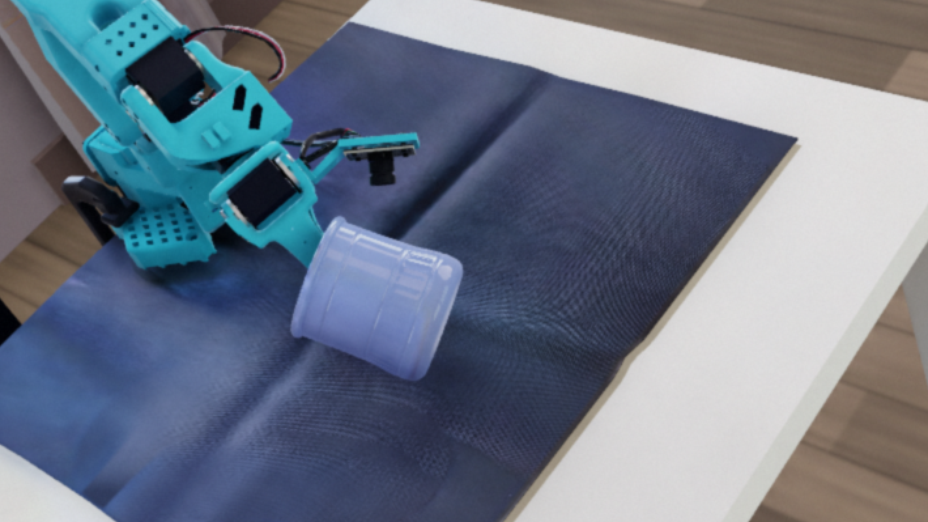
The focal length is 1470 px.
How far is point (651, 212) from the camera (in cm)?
86.5
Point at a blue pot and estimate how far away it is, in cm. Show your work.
Pixel: (349, 308)
Edges: (307, 272), (445, 324)
Apparent size = sqrt((445 - 307)^2 + (324 - 272)^2) = 147 px
Actual size ≈ 7.6 cm
Depth = focal length * actual size / apparent size = 1470 * 7.6 / 147 = 76.0 cm
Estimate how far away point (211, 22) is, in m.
2.531
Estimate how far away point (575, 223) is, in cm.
88.0
